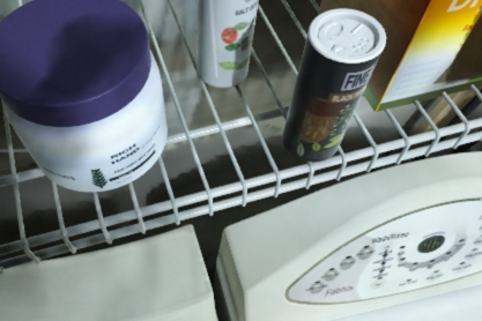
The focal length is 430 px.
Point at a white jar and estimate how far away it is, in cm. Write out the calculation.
Pixel: (73, 151)
Endpoints: (29, 153), (165, 109)
Size in pixels = sqrt((165 - 29)^2 + (153 - 109)^2) = 143 px
Physical size ≈ 8.8 cm
Distance from the camera = focal length * physical size / size in pixels = 430 * 8.8 / 143 = 26.5 cm
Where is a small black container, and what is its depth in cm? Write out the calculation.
Pixel: (328, 94)
Endpoints: (292, 155), (358, 10)
Size in pixels = sqrt((358 - 292)^2 + (155 - 10)^2) = 159 px
Physical size ≈ 9.7 cm
Distance from the camera = focal length * physical size / size in pixels = 430 * 9.7 / 159 = 26.2 cm
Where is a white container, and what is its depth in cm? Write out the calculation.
Pixel: (216, 52)
Endpoints: (197, 16), (256, 17)
Size in pixels = sqrt((256 - 197)^2 + (17 - 16)^2) = 59 px
Physical size ≈ 3.9 cm
Distance from the camera = focal length * physical size / size in pixels = 430 * 3.9 / 59 = 28.4 cm
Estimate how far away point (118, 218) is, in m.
0.289
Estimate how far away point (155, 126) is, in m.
0.274
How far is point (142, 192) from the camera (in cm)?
88.4
